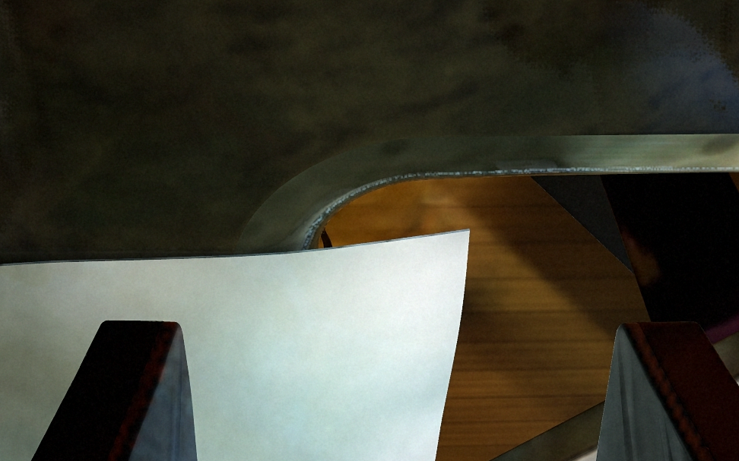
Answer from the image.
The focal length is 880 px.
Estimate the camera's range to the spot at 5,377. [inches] 9.2 inches
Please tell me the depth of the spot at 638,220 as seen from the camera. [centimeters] 56.7 centimeters
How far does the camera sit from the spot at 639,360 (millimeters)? 73 millimeters
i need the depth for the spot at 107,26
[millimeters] 170 millimeters
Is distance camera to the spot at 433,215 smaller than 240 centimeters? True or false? True
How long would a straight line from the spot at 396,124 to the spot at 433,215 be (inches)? 48.8 inches
